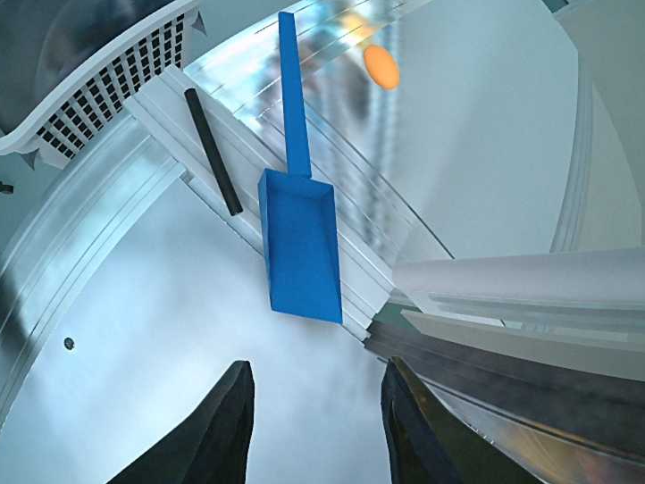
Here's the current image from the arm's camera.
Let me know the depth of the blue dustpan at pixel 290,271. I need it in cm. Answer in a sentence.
Relative to the camera, the blue dustpan at pixel 290,271 sits at a depth of 22.9 cm.
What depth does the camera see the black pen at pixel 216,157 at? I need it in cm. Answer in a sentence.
The black pen at pixel 216,157 is at a depth of 21.6 cm.
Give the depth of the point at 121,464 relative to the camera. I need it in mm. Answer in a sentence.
The camera is separated from the point at 121,464 by 168 mm.
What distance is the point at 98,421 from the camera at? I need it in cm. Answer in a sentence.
The range from the camera to the point at 98,421 is 16.8 cm.
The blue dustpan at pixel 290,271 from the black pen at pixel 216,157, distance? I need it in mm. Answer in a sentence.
The estimated distance from the black pen at pixel 216,157 to the blue dustpan at pixel 290,271 is 107 mm.
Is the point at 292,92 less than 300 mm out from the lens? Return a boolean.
True
